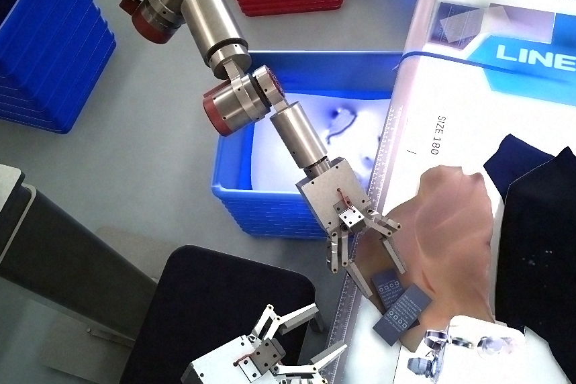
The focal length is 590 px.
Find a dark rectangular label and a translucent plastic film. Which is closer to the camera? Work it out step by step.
Dark rectangular label: pixel (386, 284), depth ≈ 96.1 cm
Translucent plastic film: pixel (496, 19), depth ≈ 119.5 cm
Compare the depths: 96.1 < 119.5
Closer: dark rectangular label
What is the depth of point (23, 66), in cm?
177.7
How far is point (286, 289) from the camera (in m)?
1.279
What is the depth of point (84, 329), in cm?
169.7
